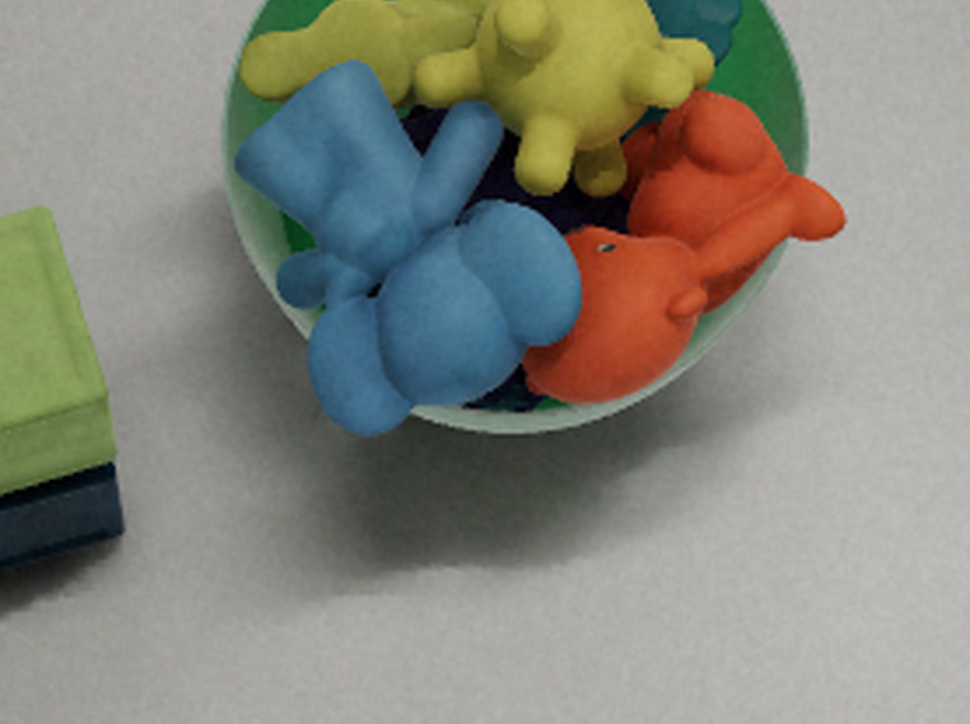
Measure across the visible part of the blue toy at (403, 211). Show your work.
True size ≈ 9.2 cm
Endpoints: (348, 59), (471, 401)
Apparent size = sqrt((471 - 348)^2 + (401 - 59)^2) = 363 px
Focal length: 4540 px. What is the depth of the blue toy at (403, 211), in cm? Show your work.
Depth = focal length * true size / apparent size = 4540 * 9.2 / 363 = 115.1 cm
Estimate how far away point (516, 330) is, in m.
1.122
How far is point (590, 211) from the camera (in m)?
1.173
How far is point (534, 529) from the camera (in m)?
1.221
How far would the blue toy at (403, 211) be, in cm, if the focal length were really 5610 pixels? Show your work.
Depth = focal length * true size / apparent size = 5610 * 9.2 / 363 = 142.2 cm
